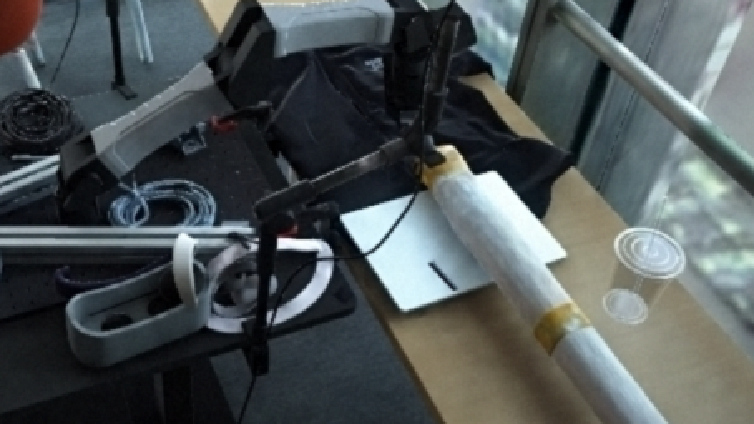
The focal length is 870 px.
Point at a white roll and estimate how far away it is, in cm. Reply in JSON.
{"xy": [465, 205], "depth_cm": 131.5}
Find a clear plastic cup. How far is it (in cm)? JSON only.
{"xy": [635, 298], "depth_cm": 122.5}
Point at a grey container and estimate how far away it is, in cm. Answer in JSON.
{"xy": [151, 295], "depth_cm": 118.8}
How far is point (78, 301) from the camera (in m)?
1.13
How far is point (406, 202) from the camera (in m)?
1.40
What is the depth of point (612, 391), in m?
1.09
